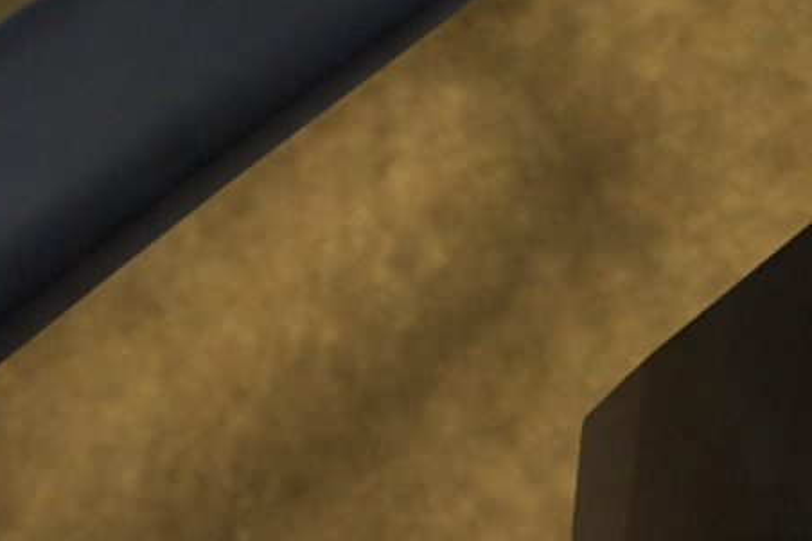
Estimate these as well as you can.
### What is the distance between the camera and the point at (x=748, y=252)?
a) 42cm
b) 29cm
b) 29cm

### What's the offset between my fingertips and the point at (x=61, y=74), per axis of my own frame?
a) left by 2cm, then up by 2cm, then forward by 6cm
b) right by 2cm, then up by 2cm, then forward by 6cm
a) left by 2cm, then up by 2cm, then forward by 6cm

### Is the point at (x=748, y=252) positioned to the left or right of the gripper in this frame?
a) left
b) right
b) right

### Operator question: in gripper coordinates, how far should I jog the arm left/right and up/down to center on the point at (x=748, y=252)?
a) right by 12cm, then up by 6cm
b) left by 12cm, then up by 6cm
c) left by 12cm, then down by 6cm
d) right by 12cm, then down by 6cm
d) right by 12cm, then down by 6cm

